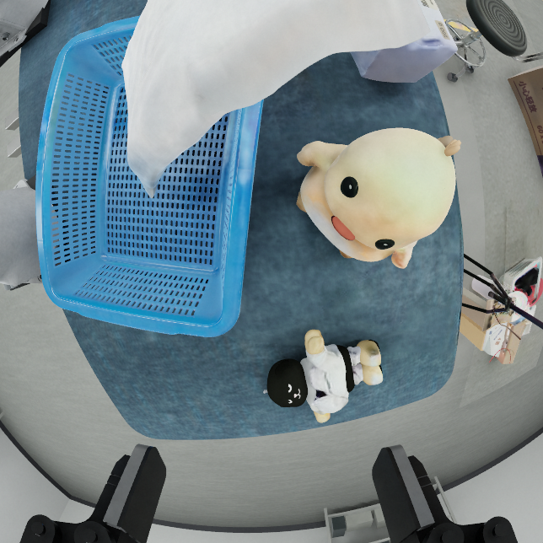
How far is the yellow plush toy at x=380, y=204 from the stool at x=463, y=42 (centimeters)? 132.7 centimeters
In this image, is the white pouch at x=177, y=65 over 5 centimeters away from the camera? (yes/no) yes
How much deeper does the stool at x=463, y=42 sit in the image than the yellow plush toy at x=380, y=204 (centimeters)? 47.1 centimeters
distance camera the blue basket at x=234, y=180
In centimeters, please. 22.5 centimeters
please estimate depth for the point at x=301, y=305
In centimeters, please. 37.7 centimeters
So is the point at x=165, y=350 further from the camera than 20 centimeters, would you say? (yes/no) yes
